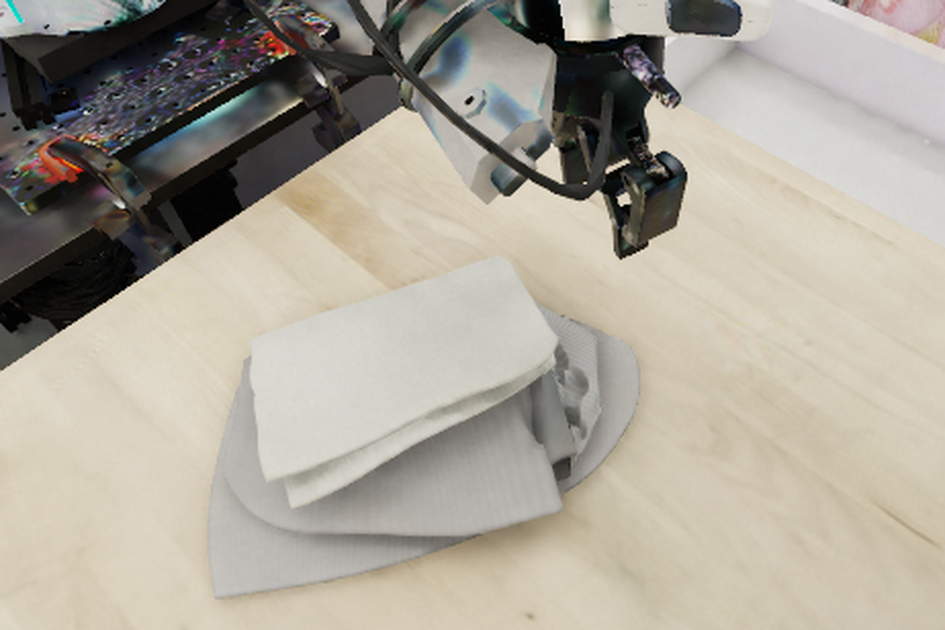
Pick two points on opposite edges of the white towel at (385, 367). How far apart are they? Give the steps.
Real size ≈ 18.6 cm
Edges: (257, 432), (529, 296)
Apparent size = √((529 - 257)² + (432 - 296)²) = 304 px
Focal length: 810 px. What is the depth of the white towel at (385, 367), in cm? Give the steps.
Distance from the camera = focal length × real size / apparent size = 810 × 18.6 / 304 = 49.6 cm
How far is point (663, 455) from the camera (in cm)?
53.8
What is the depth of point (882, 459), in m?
0.54
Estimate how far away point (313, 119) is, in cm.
202.6
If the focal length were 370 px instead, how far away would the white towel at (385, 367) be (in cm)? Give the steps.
Distance from the camera = focal length × real size / apparent size = 370 × 18.6 / 304 = 22.6 cm
